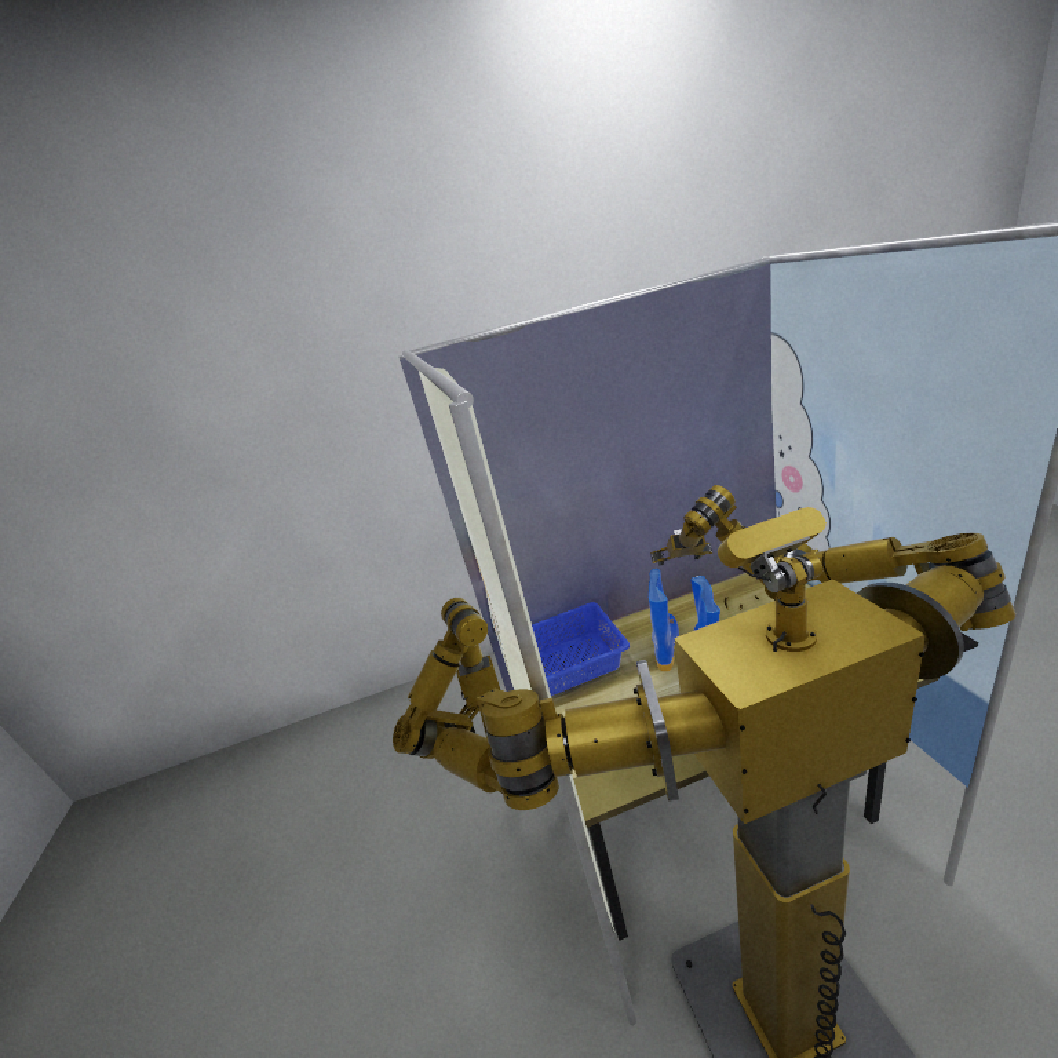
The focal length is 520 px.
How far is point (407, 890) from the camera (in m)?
1.866
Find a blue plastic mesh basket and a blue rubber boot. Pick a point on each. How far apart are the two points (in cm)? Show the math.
Blue plastic mesh basket: at (571, 672), depth ≈ 150.1 cm
Blue rubber boot: at (659, 609), depth ≈ 140.5 cm
Offset across the image ≈ 30.6 cm
Depth offset = 150.1 - 140.5 = 9.6 cm
Total distance = √(offset across the image² + depth offset²) = √(30.6² + 9.6²) = 32.1 cm
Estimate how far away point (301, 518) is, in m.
2.375
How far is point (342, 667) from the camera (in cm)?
273.2
